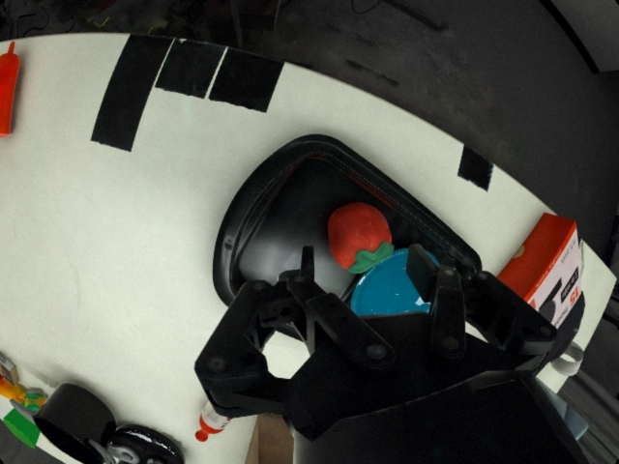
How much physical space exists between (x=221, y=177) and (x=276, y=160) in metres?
0.05

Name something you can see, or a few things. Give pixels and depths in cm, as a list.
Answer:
- black saucepan [85,417]: 18.8 cm
- stuffed strawberry [353,246]: 18.6 cm

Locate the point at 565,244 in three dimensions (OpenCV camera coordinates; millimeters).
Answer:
(316, 15, 218)

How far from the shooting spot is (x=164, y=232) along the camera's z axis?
8.01 inches

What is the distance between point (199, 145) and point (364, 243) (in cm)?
14.8

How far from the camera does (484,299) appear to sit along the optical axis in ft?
0.37

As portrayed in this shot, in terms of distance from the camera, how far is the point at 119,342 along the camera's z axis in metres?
0.22

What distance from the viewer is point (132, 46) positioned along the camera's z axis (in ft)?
0.51

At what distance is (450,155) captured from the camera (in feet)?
0.74

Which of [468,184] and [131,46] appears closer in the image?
[131,46]

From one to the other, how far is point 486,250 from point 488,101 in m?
1.22

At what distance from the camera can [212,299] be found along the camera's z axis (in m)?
0.22

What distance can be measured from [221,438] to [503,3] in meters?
2.23

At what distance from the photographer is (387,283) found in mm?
235

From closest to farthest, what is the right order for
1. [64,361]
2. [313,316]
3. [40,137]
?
1. [313,316]
2. [40,137]
3. [64,361]

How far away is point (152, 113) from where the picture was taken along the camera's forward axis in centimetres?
17.7

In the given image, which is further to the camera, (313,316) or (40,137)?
(40,137)

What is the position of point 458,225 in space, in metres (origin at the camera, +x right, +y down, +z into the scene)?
(0.156, -0.007, 0.246)
